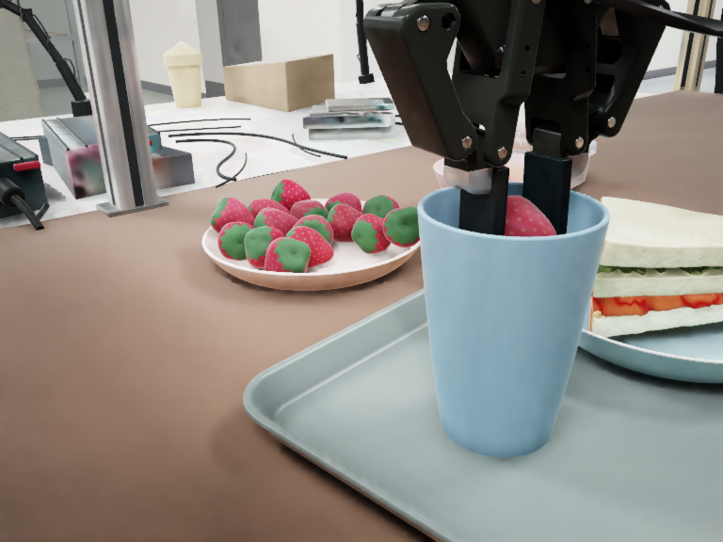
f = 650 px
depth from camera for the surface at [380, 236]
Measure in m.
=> 0.53
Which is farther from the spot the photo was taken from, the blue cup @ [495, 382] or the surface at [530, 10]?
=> blue cup @ [495, 382]
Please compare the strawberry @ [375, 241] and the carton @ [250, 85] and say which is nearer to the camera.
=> strawberry
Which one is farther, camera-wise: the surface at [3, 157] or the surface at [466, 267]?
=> surface at [3, 157]
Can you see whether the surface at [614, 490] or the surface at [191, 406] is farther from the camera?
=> surface at [191, 406]
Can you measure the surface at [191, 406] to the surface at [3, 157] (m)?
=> 0.49
